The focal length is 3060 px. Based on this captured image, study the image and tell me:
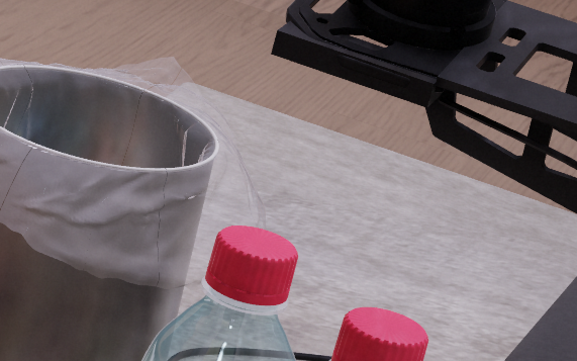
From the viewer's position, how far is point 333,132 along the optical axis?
3.206m

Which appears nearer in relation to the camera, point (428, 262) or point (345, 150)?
point (428, 262)

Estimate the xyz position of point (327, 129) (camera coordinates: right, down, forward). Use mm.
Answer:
(41, -53, 3210)

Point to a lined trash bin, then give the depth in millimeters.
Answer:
(95,129), 2255 millimeters

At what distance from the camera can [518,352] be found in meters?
2.066

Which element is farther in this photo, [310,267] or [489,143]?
[310,267]

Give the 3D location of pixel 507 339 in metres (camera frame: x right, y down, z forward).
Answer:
(0.199, 0.144, 2.791)

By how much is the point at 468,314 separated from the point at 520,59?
102.2 cm

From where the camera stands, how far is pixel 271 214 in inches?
115.47

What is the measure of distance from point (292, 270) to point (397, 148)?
83.69 inches

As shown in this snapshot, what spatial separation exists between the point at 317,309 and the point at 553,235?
1.392 feet

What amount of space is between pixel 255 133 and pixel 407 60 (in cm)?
135.2

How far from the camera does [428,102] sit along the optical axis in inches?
69.93

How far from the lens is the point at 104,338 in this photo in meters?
2.129

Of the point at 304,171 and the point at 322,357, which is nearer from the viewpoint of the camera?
the point at 322,357

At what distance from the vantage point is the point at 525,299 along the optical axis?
9.500 ft

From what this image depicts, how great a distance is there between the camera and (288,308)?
272.4 cm

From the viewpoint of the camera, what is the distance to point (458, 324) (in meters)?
2.794
